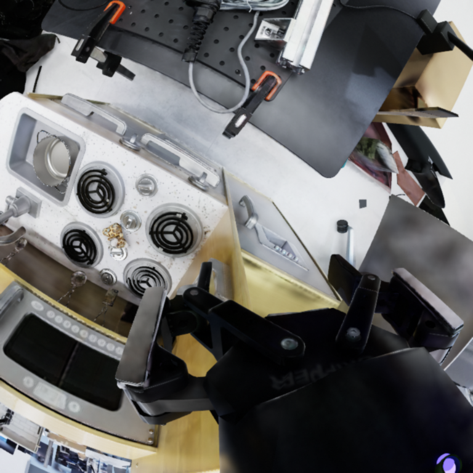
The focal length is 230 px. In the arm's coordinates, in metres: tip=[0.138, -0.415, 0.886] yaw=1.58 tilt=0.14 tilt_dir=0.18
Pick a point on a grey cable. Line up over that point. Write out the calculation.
Grey cable: pixel (263, 5)
Where the gripper would land: (226, 150)
Gap right in the picture ≈ 0.030 m
Gap up in the picture ≈ 0.280 m
Picture right, in the arm's axes = (cos(yaw), sin(yaw)) = (cos(1.58), sin(1.58)) = (-0.009, 1.000)
Picture up, in the arm's axes = (-sin(yaw), cos(yaw)) = (-1.000, -0.009)
Move = gap right · picture right + gap up · picture up = 0.030 · (-0.009, 1.000) + 0.280 · (-1.000, -0.009) = (-0.280, 0.027) m
Target = tip + move = (0.138, -0.415) + (-0.280, 0.027) = (-0.142, -0.388) m
Distance to move = √((-0.280)² + 0.027²) = 0.281 m
Lined up to begin with (within 0.02 m)? 0.281 ≥ 0.02, so no
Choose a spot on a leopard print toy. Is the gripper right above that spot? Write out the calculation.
Leopard print toy: pixel (118, 239)
Where the gripper would land: (226, 150)
Gap right in the picture ≈ -0.273 m
Gap up in the picture ≈ -0.121 m
Picture right, in the arm's axes = (cos(yaw), sin(yaw)) = (cos(1.58), sin(1.58)) = (-0.009, 1.000)
Picture up, in the arm's axes = (-sin(yaw), cos(yaw)) = (-1.000, -0.009)
Move = gap right · picture right + gap up · picture up = -0.273 · (-0.009, 1.000) + (-0.121) · (-1.000, -0.009) = (0.123, -0.272) m
Target = tip + move = (0.138, -0.415) + (0.123, -0.272) = (0.261, -0.687) m
Distance to move = √(0.123² + (-0.272)²) = 0.299 m
Lined up (within 0.02 m)? 0.299 ≥ 0.02, so no
